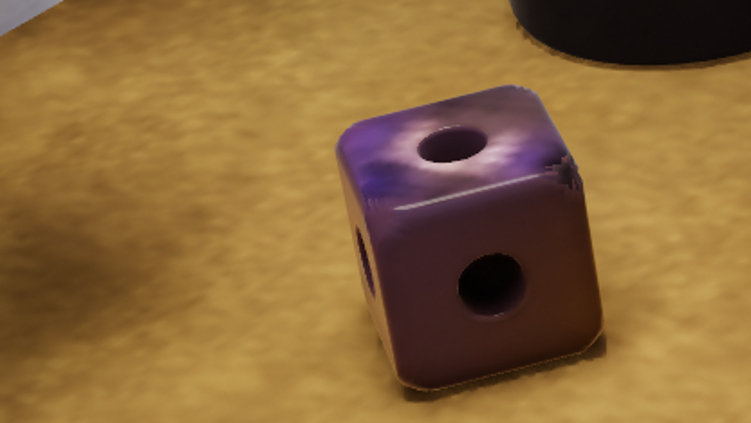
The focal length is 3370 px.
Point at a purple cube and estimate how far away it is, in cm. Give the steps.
Position in the image: (484, 252)
Opposite edges: (439, 101), (506, 372)
Size in the image = √((506 - 439)² + (372 - 101)²) = 279 px
Actual size ≈ 4.7 cm
Depth = focal length × actual size / size in the image = 3370 × 4.7 / 279 = 56.8 cm
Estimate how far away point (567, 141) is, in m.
0.616
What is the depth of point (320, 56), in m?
0.662
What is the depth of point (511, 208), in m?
0.535
